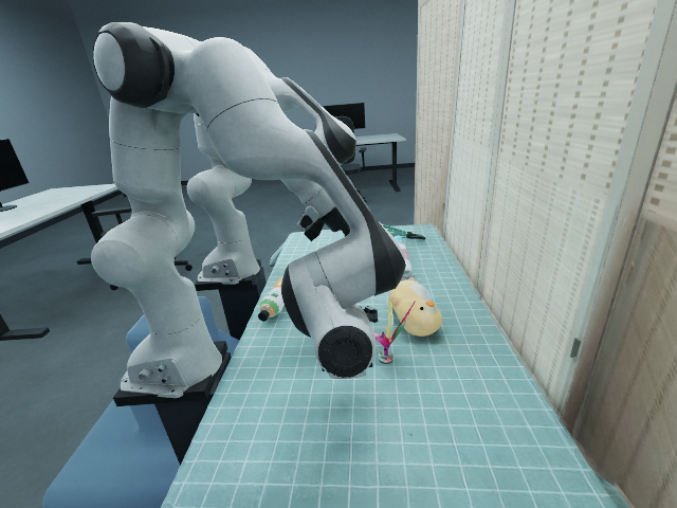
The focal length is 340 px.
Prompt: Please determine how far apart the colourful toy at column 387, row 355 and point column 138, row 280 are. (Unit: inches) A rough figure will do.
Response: 22 inches

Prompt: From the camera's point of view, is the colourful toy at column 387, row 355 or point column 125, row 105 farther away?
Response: the colourful toy at column 387, row 355

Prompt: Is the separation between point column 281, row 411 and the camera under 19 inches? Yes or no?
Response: no

